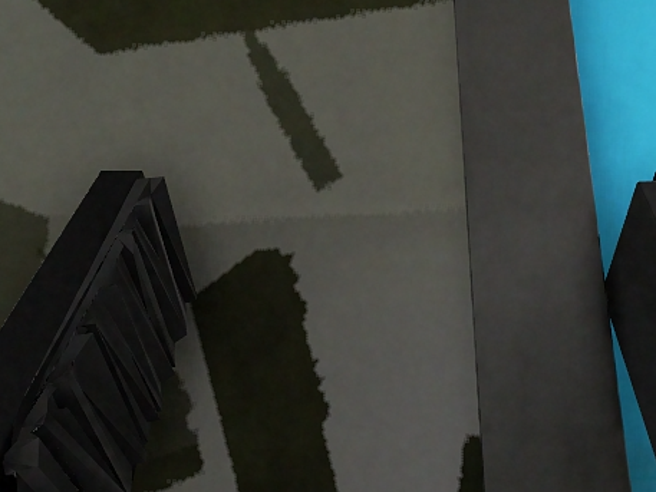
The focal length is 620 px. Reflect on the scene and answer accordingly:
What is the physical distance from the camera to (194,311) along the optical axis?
12.6 cm

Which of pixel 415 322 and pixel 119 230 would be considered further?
pixel 415 322

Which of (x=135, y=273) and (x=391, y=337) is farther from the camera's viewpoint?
(x=391, y=337)

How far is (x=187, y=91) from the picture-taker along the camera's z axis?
0.138 meters

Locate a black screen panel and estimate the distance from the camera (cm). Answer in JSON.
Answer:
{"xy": [553, 369], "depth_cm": 10.4}

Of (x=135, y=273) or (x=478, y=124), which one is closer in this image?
(x=135, y=273)

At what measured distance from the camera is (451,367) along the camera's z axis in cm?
11.0

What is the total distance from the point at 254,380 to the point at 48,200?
0.062 metres

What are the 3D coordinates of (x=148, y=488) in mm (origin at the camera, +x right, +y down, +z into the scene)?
(-32, 43, 122)

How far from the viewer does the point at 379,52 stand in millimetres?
127

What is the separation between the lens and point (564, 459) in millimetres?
101

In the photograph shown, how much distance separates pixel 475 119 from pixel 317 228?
38 mm

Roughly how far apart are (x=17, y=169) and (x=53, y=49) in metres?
0.030

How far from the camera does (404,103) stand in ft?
0.403

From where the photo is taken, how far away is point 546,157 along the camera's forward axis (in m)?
0.111

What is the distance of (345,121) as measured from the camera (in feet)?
0.412

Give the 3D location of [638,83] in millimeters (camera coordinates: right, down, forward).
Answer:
(70, -36, 130)
